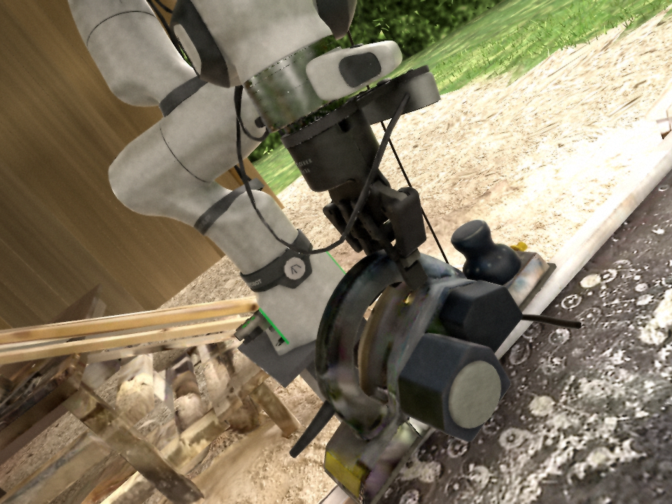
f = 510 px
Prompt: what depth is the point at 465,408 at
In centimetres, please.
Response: 41.2 centimetres

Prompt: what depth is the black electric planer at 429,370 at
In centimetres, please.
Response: 43.1 centimetres

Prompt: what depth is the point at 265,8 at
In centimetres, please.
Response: 38.7 centimetres

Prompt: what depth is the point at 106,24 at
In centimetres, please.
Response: 71.9 centimetres

